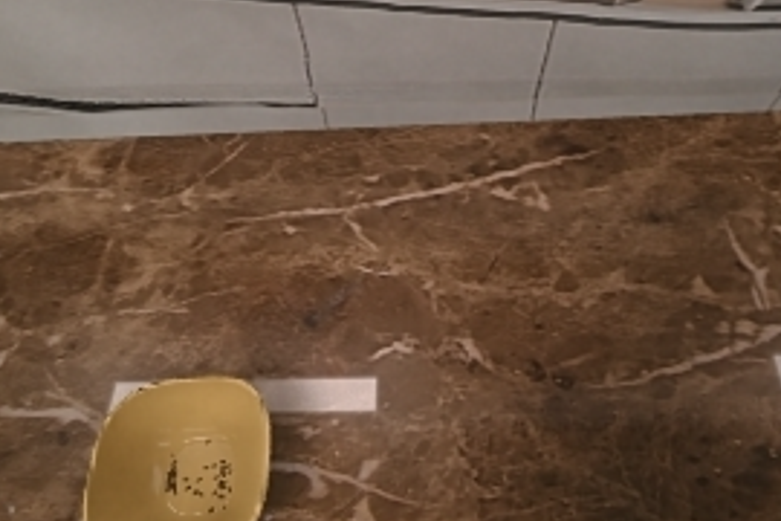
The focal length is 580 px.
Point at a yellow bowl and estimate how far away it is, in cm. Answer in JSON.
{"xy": [212, 444], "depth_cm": 34.1}
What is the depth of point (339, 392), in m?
0.358
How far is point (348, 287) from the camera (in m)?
0.397
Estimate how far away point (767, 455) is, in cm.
32.8
